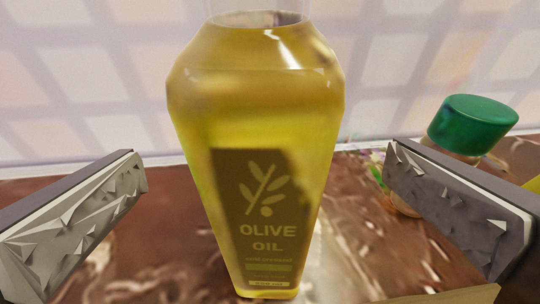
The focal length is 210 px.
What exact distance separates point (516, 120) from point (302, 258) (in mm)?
139

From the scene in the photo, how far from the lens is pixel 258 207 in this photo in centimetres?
6.6

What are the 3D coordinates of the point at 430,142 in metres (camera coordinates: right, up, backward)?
(0.111, 0.007, -0.144)

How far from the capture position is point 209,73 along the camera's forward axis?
0.133ft

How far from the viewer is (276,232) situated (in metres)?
0.08

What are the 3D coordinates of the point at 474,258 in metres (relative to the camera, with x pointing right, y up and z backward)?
(0.041, -0.021, -0.041)

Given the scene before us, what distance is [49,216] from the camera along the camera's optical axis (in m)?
0.04

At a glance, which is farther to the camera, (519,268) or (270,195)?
(270,195)

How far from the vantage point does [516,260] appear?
1.38 inches

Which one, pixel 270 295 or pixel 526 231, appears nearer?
pixel 526 231

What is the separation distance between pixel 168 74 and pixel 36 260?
0.04m

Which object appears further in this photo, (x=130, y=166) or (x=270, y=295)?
(x=270, y=295)

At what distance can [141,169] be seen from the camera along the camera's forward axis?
0.07 meters

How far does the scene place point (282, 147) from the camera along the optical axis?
4.9 cm

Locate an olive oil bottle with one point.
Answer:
[233,126]

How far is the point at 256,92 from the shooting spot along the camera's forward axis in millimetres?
41

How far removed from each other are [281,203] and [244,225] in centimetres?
1.9

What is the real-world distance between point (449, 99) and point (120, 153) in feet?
0.58
